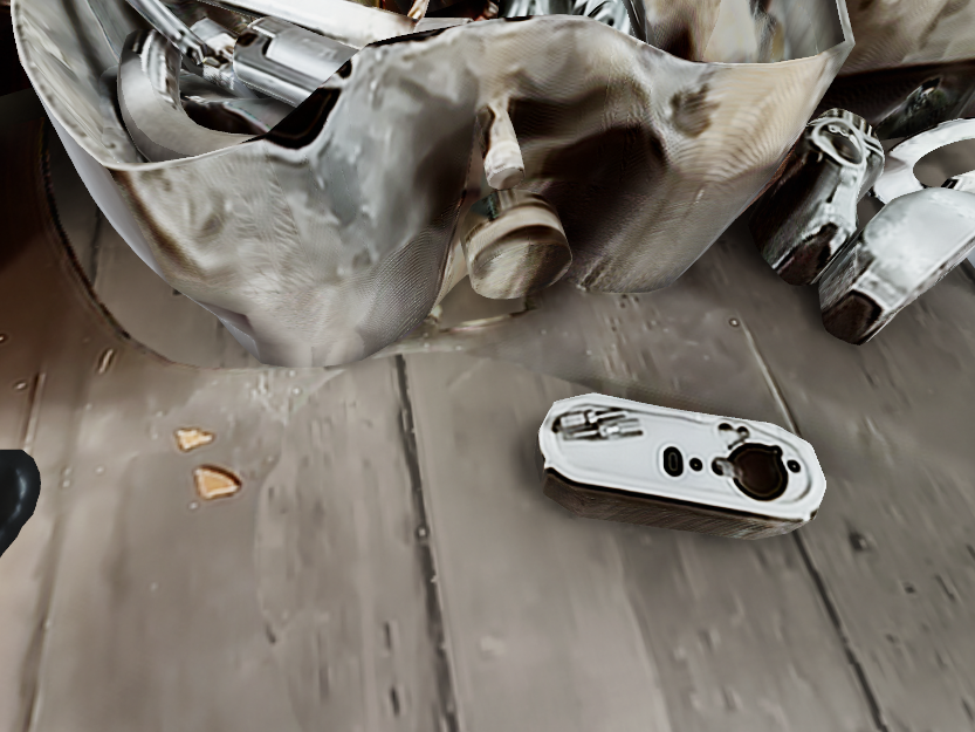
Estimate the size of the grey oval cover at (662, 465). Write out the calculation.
Actual span ≈ 13.1 cm
Edge pixels: (535, 447), (824, 489)
Span in the image = √((824 − 535)² + (489 − 447)²) = 292 px
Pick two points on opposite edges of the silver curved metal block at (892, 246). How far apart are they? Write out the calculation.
Actual span ≈ 4.7 cm
Edge pixels: (869, 220), (929, 288)
Span in the image = √((929 − 869)² + (288 − 220)²) = 91 px
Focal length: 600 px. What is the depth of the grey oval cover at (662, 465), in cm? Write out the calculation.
Depth = focal length × actual span / span in the image = 600 × 13.1 / 292 = 26.9 cm
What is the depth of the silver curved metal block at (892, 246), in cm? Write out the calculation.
Depth = focal length × actual span / span in the image = 600 × 4.7 / 91 = 31.0 cm
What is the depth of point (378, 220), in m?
0.245
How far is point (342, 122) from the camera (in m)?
0.221
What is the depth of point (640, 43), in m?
0.235
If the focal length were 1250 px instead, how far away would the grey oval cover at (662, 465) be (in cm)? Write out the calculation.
Depth = focal length × actual span / span in the image = 1250 × 13.1 / 292 = 56.1 cm
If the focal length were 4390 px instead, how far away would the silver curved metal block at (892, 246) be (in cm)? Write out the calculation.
Depth = focal length × actual span / span in the image = 4390 × 4.7 / 91 = 226.7 cm
